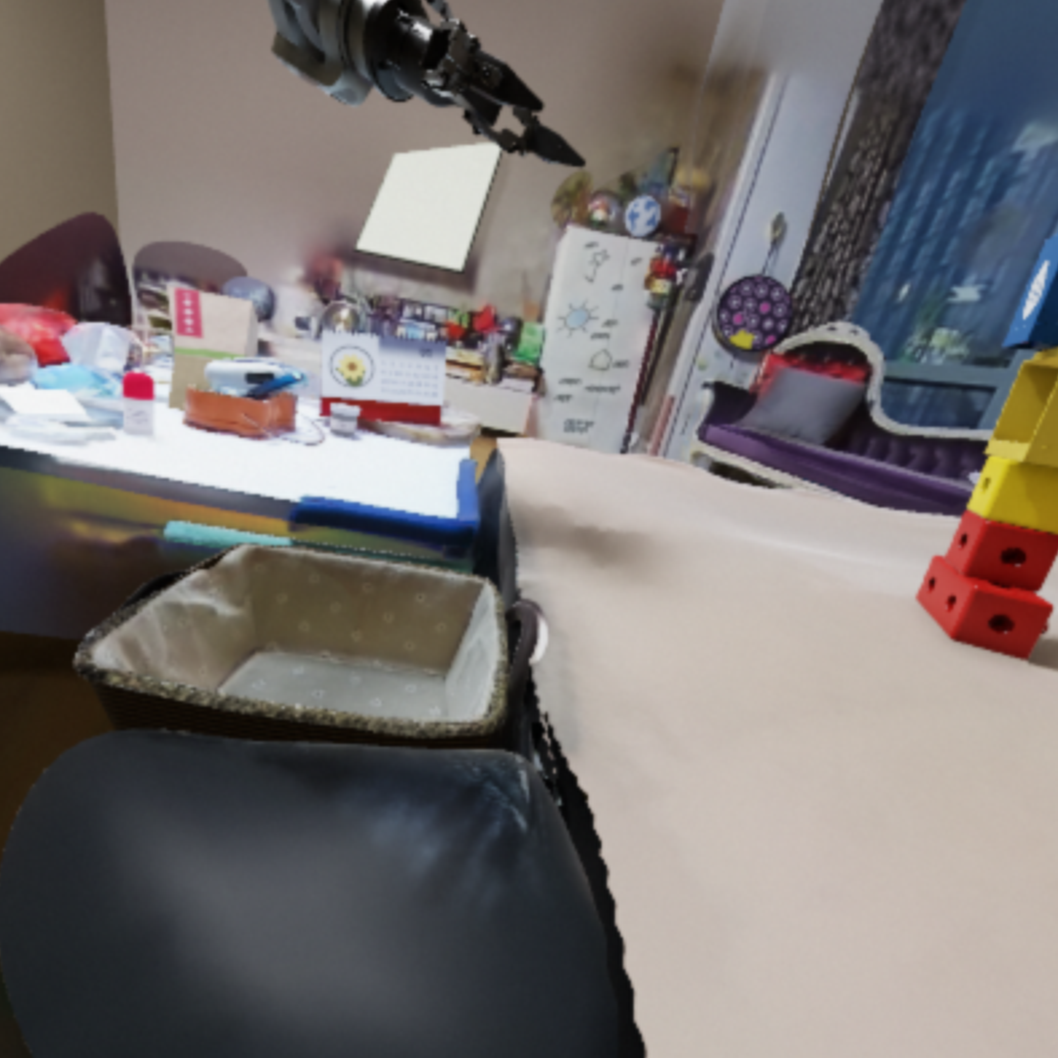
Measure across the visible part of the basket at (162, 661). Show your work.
True size ≈ 25.1 cm
Opposite edges: (91, 631), (528, 659)
Size in pixels = √((528 - 91)² + (659 - 631)²) = 438 px
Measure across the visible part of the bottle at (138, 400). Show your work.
True size ≈ 8.7 cm
Opposite edges: (138, 371), (138, 437)
Size in pixels = 437 - 371 = 66 px
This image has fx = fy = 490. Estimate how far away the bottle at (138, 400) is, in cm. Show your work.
Distance = focal length · true size / size in pixels = 490 · 8.7 / 66 = 64.6 cm
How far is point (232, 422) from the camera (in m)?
0.76
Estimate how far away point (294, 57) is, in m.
0.46
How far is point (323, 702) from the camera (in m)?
0.37
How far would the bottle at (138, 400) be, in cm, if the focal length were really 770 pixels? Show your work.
Distance = focal length · true size / size in pixels = 770 · 8.7 / 66 = 101.5 cm
